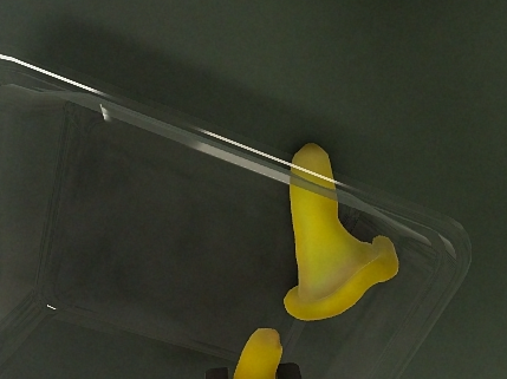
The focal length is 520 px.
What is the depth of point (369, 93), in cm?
17.5
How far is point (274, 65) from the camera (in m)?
0.169
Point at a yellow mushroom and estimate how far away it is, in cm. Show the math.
Pixel: (344, 270)
Opposite edges: (295, 252), (394, 257)
Span in pixels = sqrt((394 - 295)**2 + (257 - 252)**2) = 99 px
Physical span ~ 3.6 cm
Depth = focal length * physical span / span in pixels = 520 * 3.6 / 99 = 18.9 cm
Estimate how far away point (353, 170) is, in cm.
18.9
